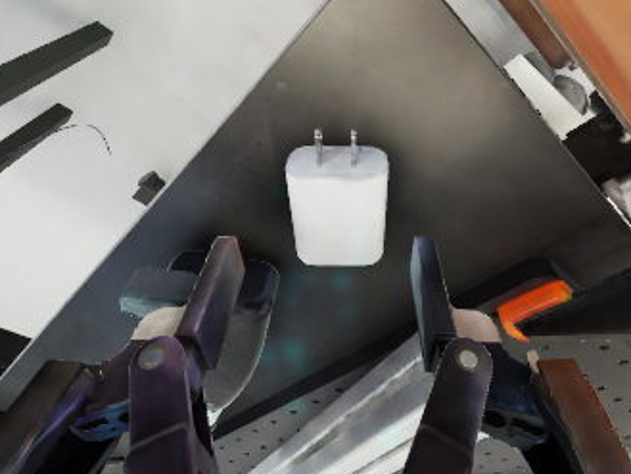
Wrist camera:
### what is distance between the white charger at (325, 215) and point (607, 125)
about 7.5 inches

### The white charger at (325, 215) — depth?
about 5.7 inches

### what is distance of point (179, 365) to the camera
about 4.0 inches

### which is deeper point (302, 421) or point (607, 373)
point (302, 421)

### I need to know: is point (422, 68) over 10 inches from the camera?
no

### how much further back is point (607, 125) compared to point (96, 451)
about 3.2 inches

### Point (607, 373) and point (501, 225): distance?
about 6.0 inches

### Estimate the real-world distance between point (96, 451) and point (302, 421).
about 9.0 inches

